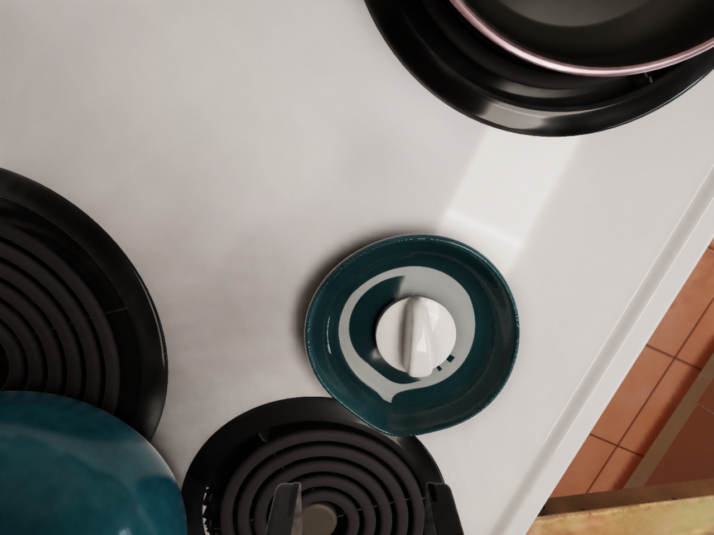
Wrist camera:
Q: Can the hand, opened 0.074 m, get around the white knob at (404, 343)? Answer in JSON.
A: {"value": true}
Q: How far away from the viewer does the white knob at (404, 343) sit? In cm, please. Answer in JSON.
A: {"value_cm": 22.9}
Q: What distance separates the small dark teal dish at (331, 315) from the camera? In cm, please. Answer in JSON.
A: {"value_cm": 23.4}
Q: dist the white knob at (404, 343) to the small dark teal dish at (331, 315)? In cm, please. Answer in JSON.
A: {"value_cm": 4.8}
